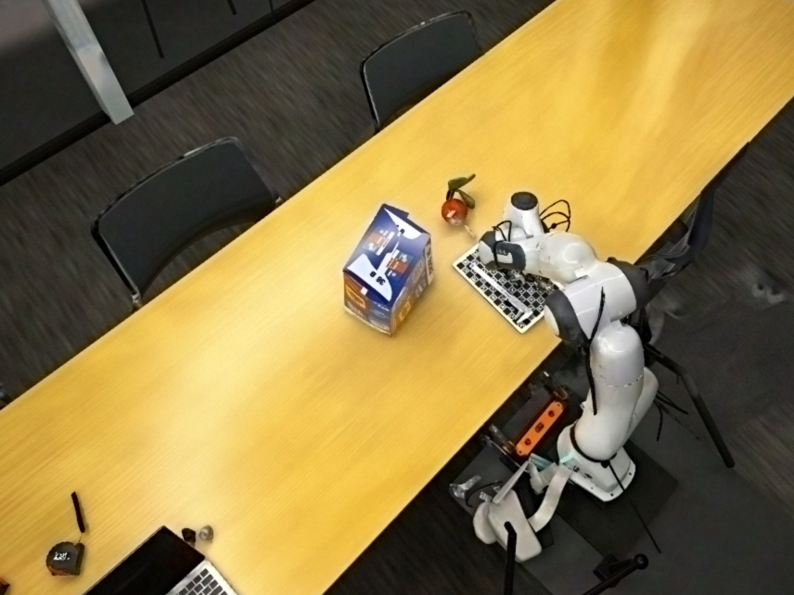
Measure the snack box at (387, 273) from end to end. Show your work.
Actual size: about 30.5 cm
Opposite edges: (360, 319), (417, 224)
Apparent size = sqrt((417 - 360)^2 + (319 - 224)^2) = 111 px
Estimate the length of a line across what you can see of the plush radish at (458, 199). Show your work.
Actual size: about 14.9 cm
Opposite edges: (457, 225), (459, 177)
Apparent size = sqrt((459 - 457)^2 + (225 - 177)^2) = 48 px
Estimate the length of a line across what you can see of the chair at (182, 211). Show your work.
Actual size: about 49.2 cm
Opposite edges: (111, 264), (255, 159)
Apparent size = sqrt((255 - 111)^2 + (264 - 159)^2) = 178 px
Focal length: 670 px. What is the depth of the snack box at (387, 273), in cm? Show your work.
Depth = focal length * actual size / apparent size = 670 * 30.5 / 111 = 184.1 cm
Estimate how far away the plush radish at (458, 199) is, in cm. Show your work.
Depth = focal length * actual size / apparent size = 670 * 14.9 / 48 = 208.0 cm
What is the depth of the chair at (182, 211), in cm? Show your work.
Depth = focal length * actual size / apparent size = 670 * 49.2 / 178 = 185.2 cm
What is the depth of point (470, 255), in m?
2.025
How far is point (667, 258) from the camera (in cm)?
198.9
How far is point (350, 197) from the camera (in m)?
2.088
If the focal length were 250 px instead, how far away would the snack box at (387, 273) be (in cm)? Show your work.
Depth = focal length * actual size / apparent size = 250 * 30.5 / 111 = 68.7 cm
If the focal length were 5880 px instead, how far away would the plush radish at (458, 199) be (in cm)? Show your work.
Depth = focal length * actual size / apparent size = 5880 * 14.9 / 48 = 1825.2 cm
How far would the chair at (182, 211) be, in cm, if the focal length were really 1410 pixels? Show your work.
Depth = focal length * actual size / apparent size = 1410 * 49.2 / 178 = 389.7 cm
